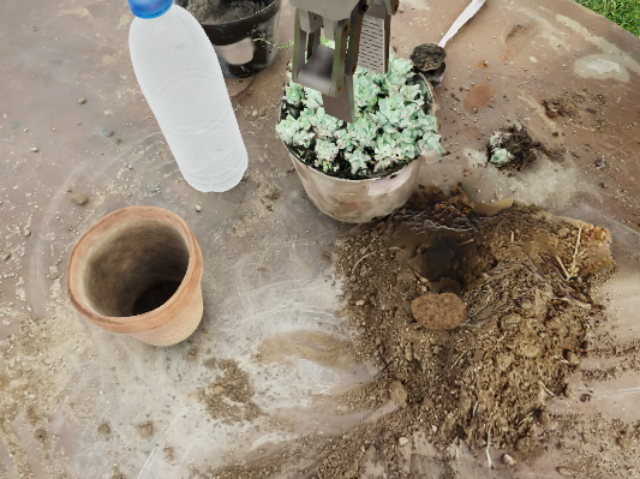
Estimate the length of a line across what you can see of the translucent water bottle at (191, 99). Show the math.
Actual span: about 6.6 cm
Edge pixels: (153, 112), (226, 88)
Span in pixels = sqrt((226 - 153)^2 + (112 - 88)^2) = 77 px
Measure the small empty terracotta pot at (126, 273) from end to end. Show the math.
Actual span: about 11.0 cm
Edge pixels: (66, 275), (201, 275)
Span in pixels = 201 - 66 = 135 px
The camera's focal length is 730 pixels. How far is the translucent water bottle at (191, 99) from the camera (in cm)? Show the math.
Distance = focal length * actual span / span in pixels = 730 * 6.6 / 77 = 62.6 cm
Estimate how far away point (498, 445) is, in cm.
59.4
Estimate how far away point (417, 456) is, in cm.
59.9
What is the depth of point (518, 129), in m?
0.760
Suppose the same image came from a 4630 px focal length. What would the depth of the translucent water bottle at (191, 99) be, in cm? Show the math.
Distance = focal length * actual span / span in pixels = 4630 * 6.6 / 77 = 396.9 cm
